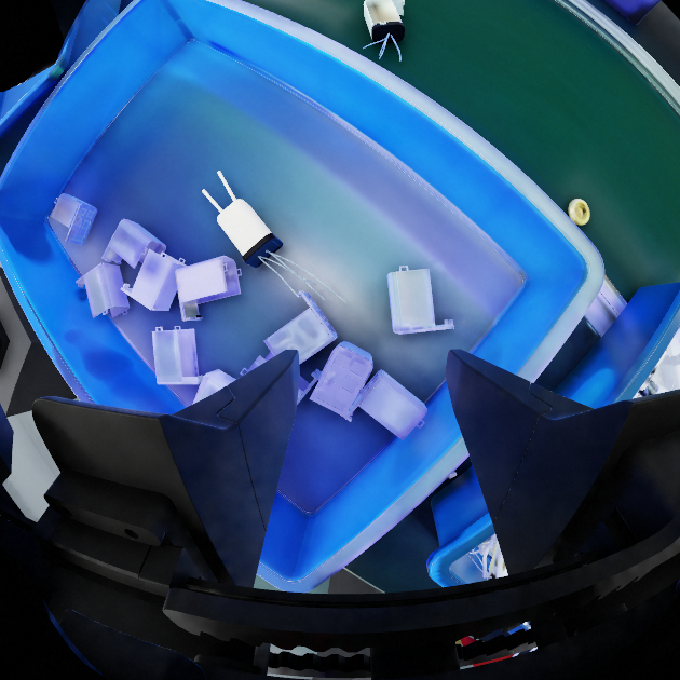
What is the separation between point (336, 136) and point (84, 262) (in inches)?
10.18

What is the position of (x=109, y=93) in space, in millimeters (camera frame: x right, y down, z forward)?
(-230, -234, 219)

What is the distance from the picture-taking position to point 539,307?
18.3 cm

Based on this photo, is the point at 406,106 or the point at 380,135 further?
the point at 380,135

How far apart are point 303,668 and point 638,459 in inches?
2.44

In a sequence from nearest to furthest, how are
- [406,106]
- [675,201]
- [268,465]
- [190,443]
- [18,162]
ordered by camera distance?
[190,443] < [268,465] < [406,106] < [18,162] < [675,201]

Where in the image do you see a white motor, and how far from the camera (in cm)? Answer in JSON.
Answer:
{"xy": [248, 243], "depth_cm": 21.7}

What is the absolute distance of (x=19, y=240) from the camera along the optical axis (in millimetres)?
209

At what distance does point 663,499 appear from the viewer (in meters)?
0.030

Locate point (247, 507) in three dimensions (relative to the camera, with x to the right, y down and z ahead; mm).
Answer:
(-20, 36, 66)

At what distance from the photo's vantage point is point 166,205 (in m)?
0.249

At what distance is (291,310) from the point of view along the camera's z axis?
9.64 inches

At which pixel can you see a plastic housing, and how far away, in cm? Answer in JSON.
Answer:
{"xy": [339, 384], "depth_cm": 20.6}

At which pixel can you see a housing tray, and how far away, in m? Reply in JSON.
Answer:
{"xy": [178, 355], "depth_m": 0.227}

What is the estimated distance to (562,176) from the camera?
8.83 inches

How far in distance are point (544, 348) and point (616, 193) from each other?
21.0 centimetres

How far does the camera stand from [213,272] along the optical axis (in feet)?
0.724

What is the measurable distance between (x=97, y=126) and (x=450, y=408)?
408 mm

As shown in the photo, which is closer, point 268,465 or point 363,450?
point 268,465

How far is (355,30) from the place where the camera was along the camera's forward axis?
0.229m
